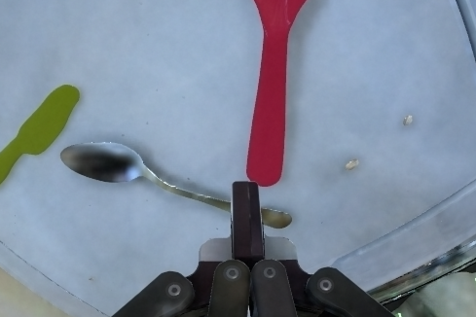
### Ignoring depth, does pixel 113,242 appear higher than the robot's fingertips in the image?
No.

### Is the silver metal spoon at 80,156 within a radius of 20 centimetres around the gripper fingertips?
Yes.

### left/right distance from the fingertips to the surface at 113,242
Left 11.2 centimetres.

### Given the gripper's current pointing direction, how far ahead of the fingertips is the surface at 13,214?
Approximately 5.2 centimetres.

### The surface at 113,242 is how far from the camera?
Approximately 24.5 centimetres.

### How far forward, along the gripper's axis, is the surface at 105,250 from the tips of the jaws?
Approximately 4.0 centimetres.

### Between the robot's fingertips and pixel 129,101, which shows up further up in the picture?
Pixel 129,101.

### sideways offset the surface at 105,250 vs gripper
Left 12.5 centimetres.

